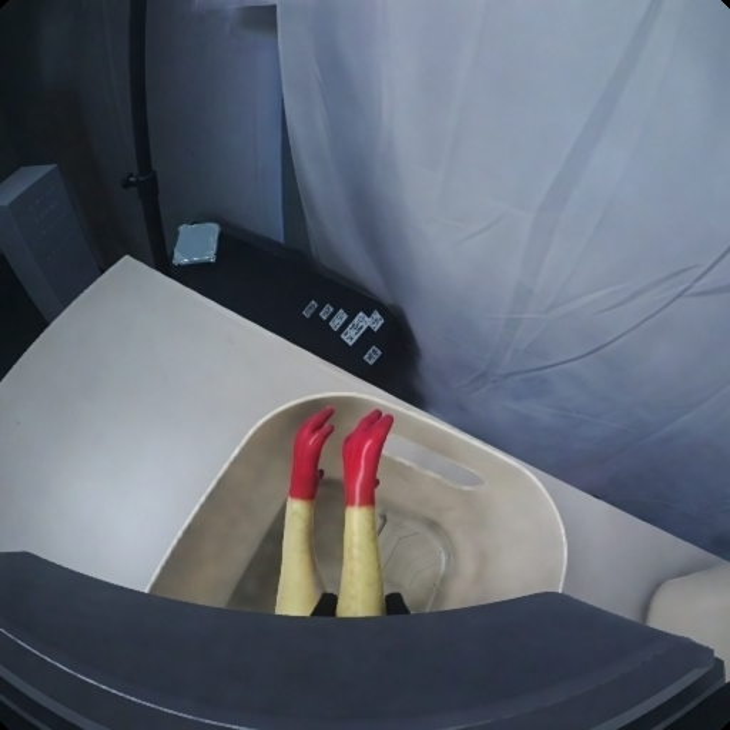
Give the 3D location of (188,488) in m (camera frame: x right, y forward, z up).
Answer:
(-0.154, 0.268, -0.108)

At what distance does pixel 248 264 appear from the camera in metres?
0.59

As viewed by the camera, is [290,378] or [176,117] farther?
[176,117]

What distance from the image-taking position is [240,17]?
336mm

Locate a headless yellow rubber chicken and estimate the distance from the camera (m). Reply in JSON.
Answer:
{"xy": [358, 566], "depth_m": 0.112}

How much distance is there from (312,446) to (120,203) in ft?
3.93

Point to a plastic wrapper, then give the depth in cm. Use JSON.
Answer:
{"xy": [194, 251], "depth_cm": 57.4}

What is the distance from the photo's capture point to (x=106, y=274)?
0.38 meters

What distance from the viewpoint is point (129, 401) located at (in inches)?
11.77

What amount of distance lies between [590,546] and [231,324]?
46.2 cm

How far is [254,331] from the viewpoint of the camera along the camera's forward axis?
368 millimetres

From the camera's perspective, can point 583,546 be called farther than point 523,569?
Yes

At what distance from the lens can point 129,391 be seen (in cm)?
30.5

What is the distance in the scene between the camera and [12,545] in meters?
0.19

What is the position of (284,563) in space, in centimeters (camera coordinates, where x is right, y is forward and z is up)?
(-3.9, 14.9, -9.7)

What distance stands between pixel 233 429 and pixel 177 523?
102 mm

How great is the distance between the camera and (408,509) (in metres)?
0.27

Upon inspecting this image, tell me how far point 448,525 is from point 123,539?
280 mm

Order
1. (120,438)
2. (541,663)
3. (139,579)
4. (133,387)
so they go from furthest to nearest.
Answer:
(133,387)
(120,438)
(139,579)
(541,663)
